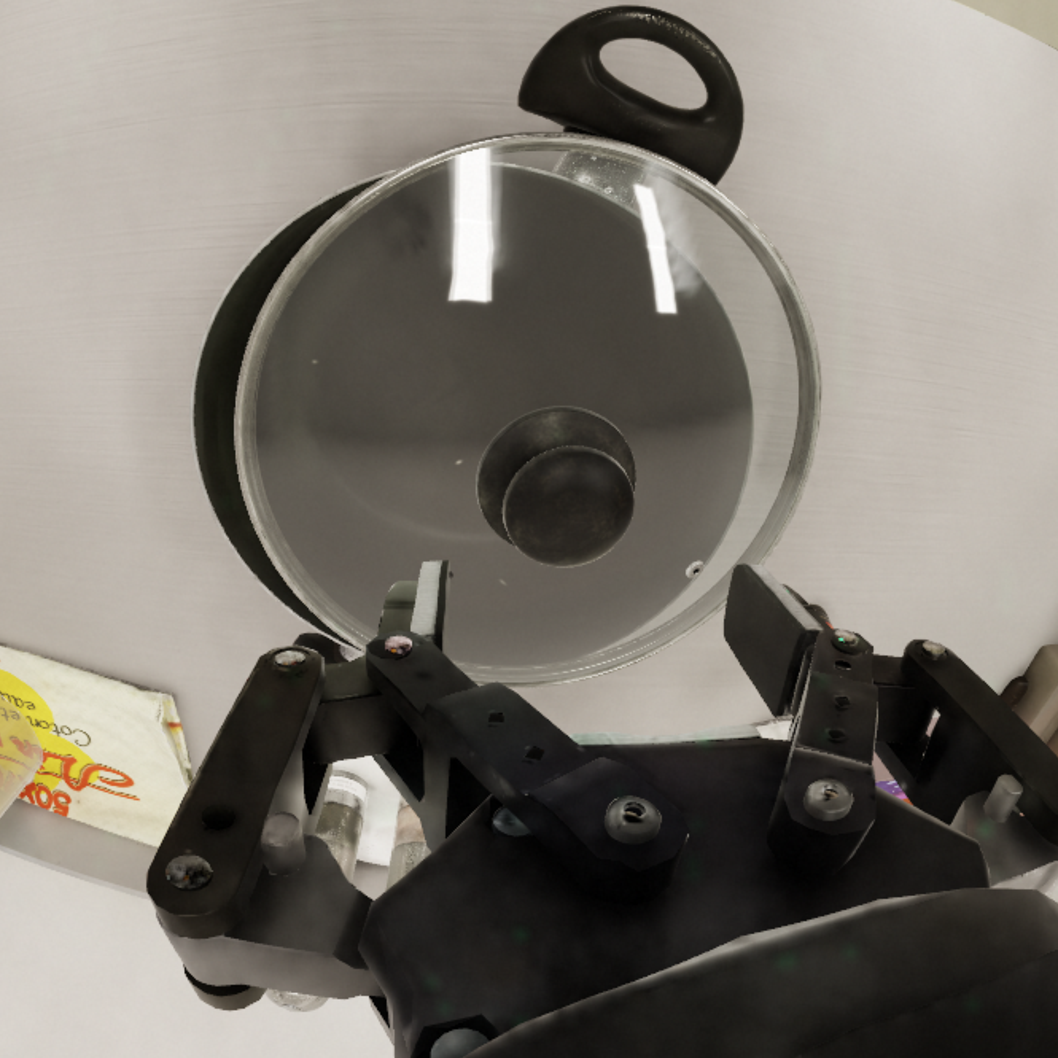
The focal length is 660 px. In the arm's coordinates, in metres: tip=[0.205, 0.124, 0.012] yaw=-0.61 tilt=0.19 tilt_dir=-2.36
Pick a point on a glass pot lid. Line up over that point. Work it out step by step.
Glass pot lid: at (514, 411)
Where the gripper would land: (571, 488)
Gap right in the picture ≈ -0.019 m
Gap up in the picture ≈ 0.015 m
Picture right, in the arm's axes = (cos(yaw), sin(yaw)) = (cos(-0.61), sin(-0.61)) = (0.820, -0.573)
Picture up, in the arm's axes = (-sin(yaw), cos(yaw)) = (0.573, 0.820)
Move = gap right × picture right + gap up × picture up = -0.019 × (0.820, -0.573) + 0.015 × (0.573, 0.820) = (-0.007, 0.023) m
New position = tip + move = (0.205, 0.124) + (-0.007, 0.023) = (0.198, 0.147) m
Length of the move = √((-0.007)² + 0.023²) = 0.024 m
Lined up before moving (within 0.02 m)? 0.024 ≥ 0.02, so no
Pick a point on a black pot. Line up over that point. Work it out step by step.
Black pot: at (608, 107)
Where the gripper would land: (571, 488)
Gap right in the picture ≈ 0.012 m
Gap up in the picture ≈ 0.119 m
Picture right, in the arm's axes = (cos(yaw), sin(yaw)) = (cos(-0.61), sin(-0.61)) = (0.820, -0.573)
Picture up, in the arm's axes = (-sin(yaw), cos(yaw)) = (0.573, 0.820)
Move = gap right × picture right + gap up × picture up = 0.012 × (0.820, -0.573) + 0.119 × (0.573, 0.820) = (0.078, 0.091) m
New position = tip + move = (0.205, 0.124) + (0.078, 0.091) = (0.283, 0.215) m
Length of the move = √(0.078² + 0.091²) = 0.120 m
Lined up before moving (within 0.02 m)? 0.120 ≥ 0.02, so no
